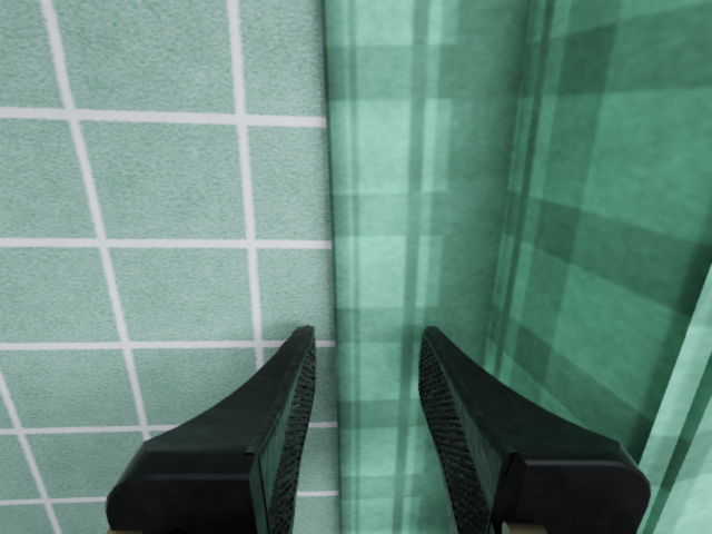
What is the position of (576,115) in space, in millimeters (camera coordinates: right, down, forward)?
(53, -37, 93)

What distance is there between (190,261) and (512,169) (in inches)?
4.24

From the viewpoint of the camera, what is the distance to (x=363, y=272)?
12.8cm

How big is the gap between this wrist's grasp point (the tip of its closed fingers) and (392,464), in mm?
60

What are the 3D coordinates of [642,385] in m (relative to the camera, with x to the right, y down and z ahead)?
(0.063, 0.026, 0.085)

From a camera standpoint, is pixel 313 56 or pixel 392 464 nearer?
pixel 313 56

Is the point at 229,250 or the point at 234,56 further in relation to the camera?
the point at 229,250

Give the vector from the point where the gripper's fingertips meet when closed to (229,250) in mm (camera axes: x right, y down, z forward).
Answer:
(-46, -36, -5)

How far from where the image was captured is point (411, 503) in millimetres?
170

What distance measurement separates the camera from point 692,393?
0.076 meters

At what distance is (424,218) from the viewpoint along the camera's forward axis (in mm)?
122

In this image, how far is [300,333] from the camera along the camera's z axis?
0.397ft

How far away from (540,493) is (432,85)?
9.9 cm

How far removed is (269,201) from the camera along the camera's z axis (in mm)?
124

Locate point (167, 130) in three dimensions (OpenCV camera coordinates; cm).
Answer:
(-5.6, -4.0, 11.4)

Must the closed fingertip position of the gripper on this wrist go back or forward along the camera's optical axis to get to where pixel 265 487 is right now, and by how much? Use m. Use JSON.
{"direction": "back", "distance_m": 0.068}

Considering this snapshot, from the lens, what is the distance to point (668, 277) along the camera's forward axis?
77mm

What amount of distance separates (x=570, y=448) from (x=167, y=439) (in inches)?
2.69

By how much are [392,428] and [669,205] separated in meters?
0.119

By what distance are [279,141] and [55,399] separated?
0.430ft

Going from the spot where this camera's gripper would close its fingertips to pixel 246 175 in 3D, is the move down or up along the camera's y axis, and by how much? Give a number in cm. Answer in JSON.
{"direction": "up", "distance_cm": 5.9}

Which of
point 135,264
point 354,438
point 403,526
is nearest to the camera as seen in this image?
point 135,264

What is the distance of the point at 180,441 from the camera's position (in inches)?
2.62

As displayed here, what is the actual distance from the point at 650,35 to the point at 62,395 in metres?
0.205

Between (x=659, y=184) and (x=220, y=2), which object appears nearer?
(x=659, y=184)

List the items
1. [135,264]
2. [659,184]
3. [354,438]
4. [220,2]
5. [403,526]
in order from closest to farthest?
[659,184], [220,2], [135,264], [354,438], [403,526]

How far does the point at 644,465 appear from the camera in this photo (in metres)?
0.083
